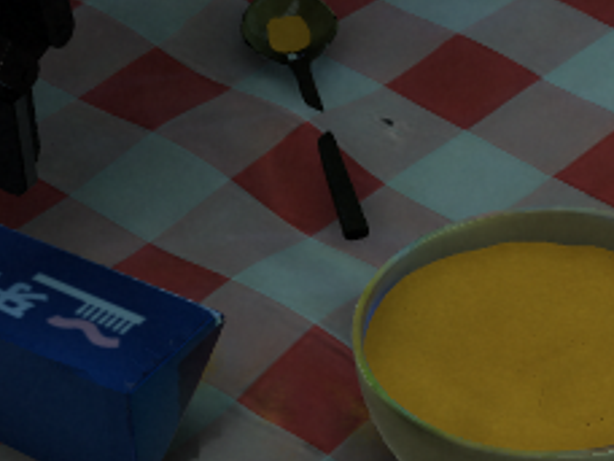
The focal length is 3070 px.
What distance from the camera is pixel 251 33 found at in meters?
1.09

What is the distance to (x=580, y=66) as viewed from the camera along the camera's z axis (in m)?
1.08

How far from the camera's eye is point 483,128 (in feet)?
3.46

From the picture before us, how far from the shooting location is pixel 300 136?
104.5 centimetres

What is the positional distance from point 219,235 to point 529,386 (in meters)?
0.17

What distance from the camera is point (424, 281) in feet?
3.00

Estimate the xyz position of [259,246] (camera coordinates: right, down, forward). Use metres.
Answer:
(-0.015, 0.005, 1.005)

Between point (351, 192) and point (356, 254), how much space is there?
0.03 m

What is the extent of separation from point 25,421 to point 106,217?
0.12 metres

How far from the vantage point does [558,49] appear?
1.09 metres

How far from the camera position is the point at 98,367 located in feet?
2.92

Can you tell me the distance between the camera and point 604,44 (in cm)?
108.8

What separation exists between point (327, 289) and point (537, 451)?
6.08 inches

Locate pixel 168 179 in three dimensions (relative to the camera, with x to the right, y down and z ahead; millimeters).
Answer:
(-47, -17, 1035)

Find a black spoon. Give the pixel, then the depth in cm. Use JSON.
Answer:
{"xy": [270, 33], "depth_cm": 109.7}
